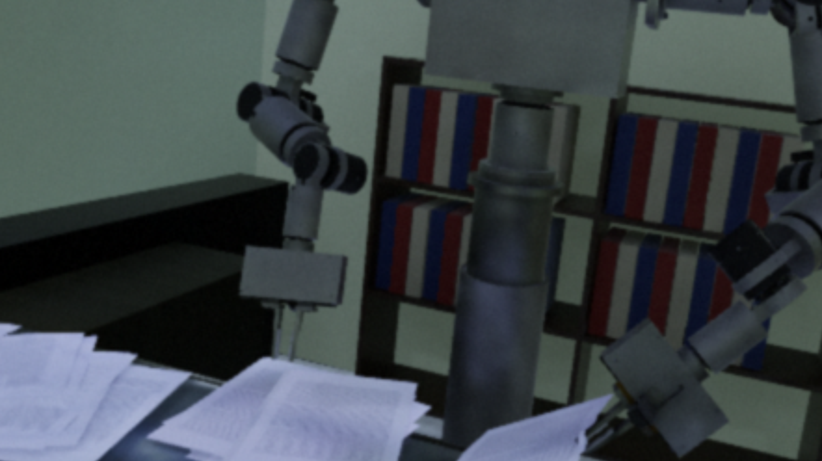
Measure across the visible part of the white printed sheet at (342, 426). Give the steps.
Actual span ~ 20.7 cm
Opposite edges: (260, 417), (403, 433)
Apparent span = sqrt((403 - 260)**2 + (433 - 417)**2) = 144 px
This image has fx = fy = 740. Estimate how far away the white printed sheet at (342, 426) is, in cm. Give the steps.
Distance = focal length * actual span / apparent span = 740 * 20.7 / 144 = 106.4 cm
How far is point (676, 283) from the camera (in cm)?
228.8
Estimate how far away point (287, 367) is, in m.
1.25
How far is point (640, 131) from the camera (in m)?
2.27
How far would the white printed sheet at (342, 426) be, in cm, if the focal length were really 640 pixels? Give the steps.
Distance = focal length * actual span / apparent span = 640 * 20.7 / 144 = 92.0 cm
